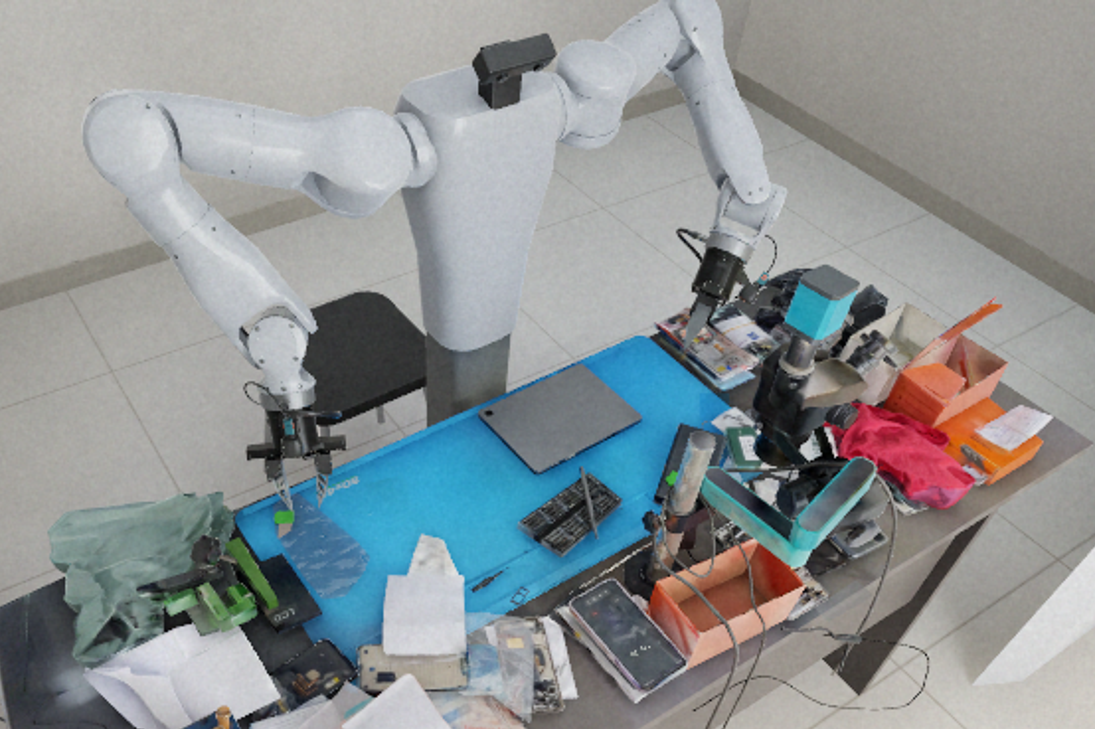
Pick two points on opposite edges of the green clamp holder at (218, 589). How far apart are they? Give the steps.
True span ≈ 13.1 cm
Edge pixels: (170, 614), (254, 561)
Span in pixels = √((254 - 170)² + (614 - 561)²) = 99 px
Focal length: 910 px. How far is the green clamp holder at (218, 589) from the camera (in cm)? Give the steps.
Depth = focal length × true span / span in pixels = 910 × 13.1 / 99 = 120.4 cm
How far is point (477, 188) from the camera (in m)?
1.273
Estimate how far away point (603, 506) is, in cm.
140.5
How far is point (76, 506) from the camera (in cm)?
238.1
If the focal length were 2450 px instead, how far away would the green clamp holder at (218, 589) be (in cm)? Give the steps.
Depth = focal length × true span / span in pixels = 2450 × 13.1 / 99 = 324.2 cm
